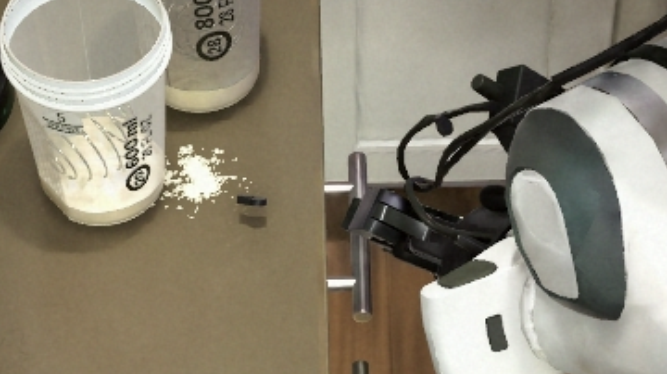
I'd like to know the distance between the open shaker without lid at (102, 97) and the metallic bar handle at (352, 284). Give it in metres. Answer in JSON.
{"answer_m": 0.28}

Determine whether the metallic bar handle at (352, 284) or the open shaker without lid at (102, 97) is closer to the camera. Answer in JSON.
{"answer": "open shaker without lid"}

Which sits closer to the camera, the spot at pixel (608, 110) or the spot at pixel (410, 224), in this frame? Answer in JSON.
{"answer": "spot at pixel (608, 110)"}

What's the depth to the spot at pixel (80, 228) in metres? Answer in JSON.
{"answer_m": 1.41}

